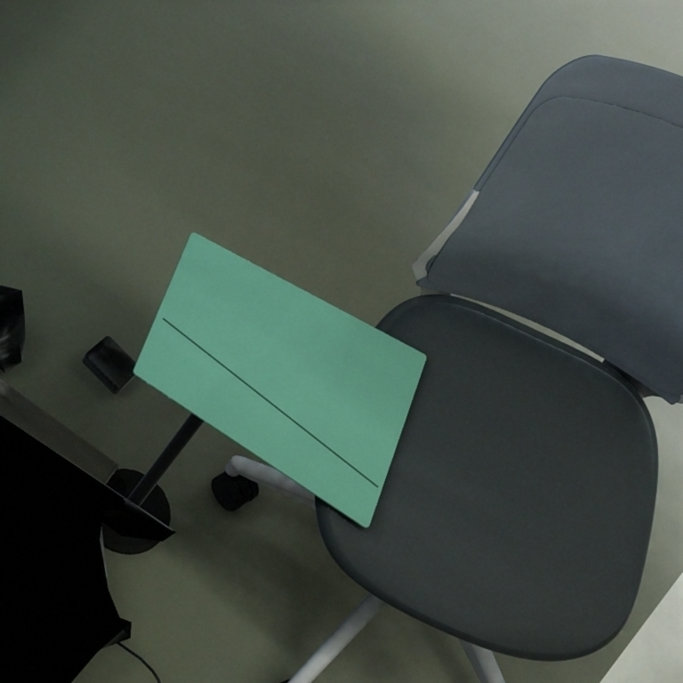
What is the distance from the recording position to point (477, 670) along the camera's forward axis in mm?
3737

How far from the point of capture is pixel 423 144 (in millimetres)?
4240

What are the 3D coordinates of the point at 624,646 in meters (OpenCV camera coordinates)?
(0.460, 0.496, 3.961)

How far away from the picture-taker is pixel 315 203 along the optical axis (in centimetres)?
411.2

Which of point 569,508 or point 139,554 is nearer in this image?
point 569,508

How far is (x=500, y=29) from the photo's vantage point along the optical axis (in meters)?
4.405

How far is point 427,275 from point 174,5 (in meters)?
1.000

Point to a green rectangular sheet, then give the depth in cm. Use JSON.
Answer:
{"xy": [325, 421], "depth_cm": 331.2}

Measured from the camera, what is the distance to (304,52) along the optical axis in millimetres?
4234

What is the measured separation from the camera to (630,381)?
11.695 ft

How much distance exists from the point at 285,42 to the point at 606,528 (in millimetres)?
1226

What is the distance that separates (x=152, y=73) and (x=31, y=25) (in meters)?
0.217

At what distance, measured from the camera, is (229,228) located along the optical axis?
4.033 metres

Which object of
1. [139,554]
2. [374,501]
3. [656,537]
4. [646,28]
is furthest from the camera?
[646,28]

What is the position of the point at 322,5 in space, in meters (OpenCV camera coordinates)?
(-0.034, -0.591, 4.290)

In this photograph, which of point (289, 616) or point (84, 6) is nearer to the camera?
point (289, 616)

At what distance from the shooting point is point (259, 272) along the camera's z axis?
3.374 m

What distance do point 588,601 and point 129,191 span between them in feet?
3.667
